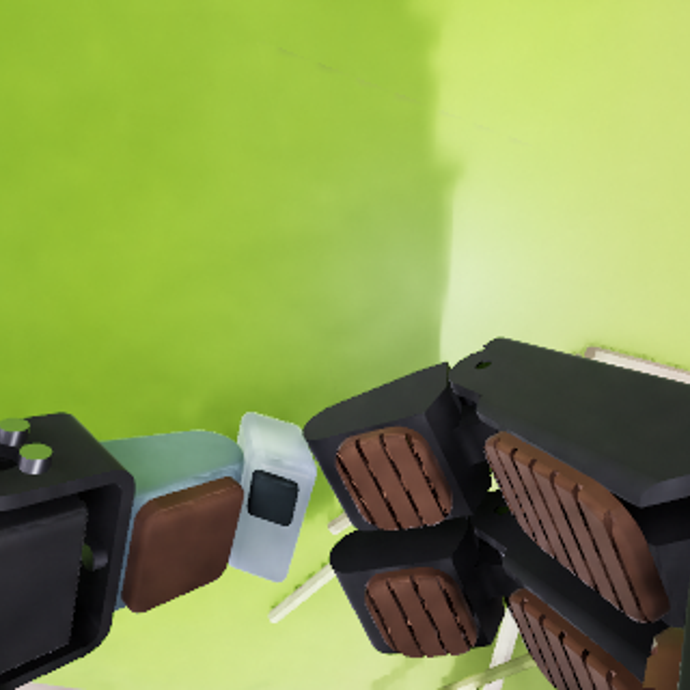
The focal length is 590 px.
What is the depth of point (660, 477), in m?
0.054
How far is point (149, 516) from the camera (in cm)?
8.0
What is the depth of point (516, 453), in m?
0.070
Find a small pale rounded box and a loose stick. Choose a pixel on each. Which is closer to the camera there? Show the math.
Small pale rounded box: at (274, 451), depth ≈ 9.5 cm
Loose stick: at (287, 606), depth ≈ 16.5 cm
Compare the depths: 9.5 < 16.5
Answer: small pale rounded box
